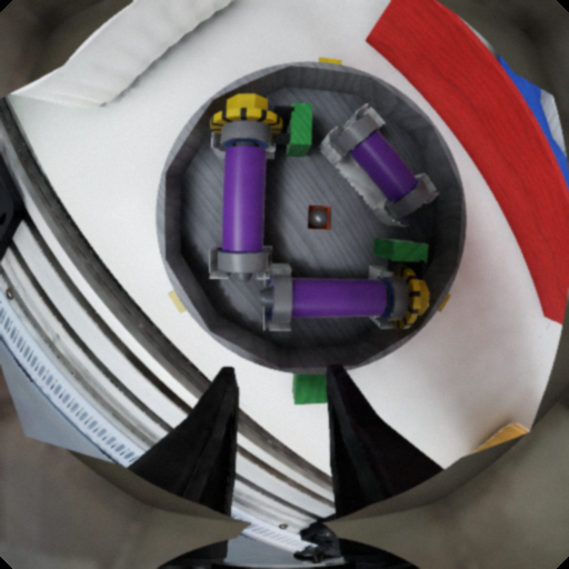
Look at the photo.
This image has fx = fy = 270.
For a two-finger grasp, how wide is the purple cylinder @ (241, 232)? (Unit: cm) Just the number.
1.7
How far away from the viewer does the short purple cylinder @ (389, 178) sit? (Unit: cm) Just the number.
10.7
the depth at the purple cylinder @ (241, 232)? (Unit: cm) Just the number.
10.7
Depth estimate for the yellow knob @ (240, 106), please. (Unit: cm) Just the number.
9.5
